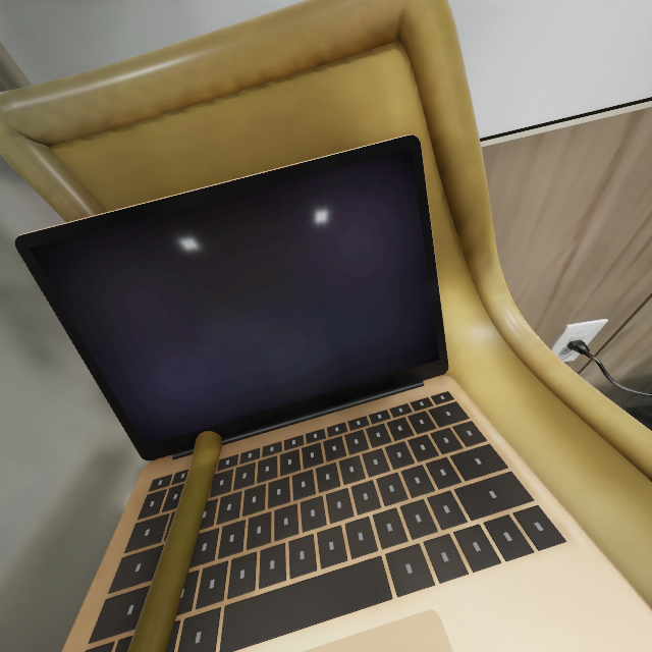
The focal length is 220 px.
Please estimate how far the gold laptop at (290, 319) lies from point (396, 397). Report lengths in metres. Digits only.
=> 0.123
From this vantage point, how far off is the gold laptop at (290, 319) (metres)? Digits only.
=> 0.189
From the camera, how far is point (594, 164) (metres)? Digits only.
=> 0.305
Estimate the real-world distance between point (297, 306) and point (13, 144). Report lengths in metres. Digits only.
=> 0.232
